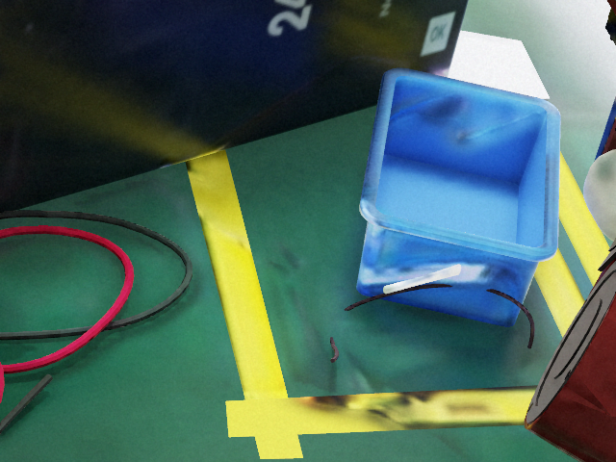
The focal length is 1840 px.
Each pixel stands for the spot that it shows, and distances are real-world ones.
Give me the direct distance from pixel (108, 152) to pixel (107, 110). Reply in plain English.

The real-world distance between pixel (108, 152) and pixel (107, 110) is approximately 0.028 meters.

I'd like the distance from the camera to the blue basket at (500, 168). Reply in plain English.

The depth of the blue basket at (500, 168) is 1.037 meters.

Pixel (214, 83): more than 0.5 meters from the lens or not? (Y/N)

Y

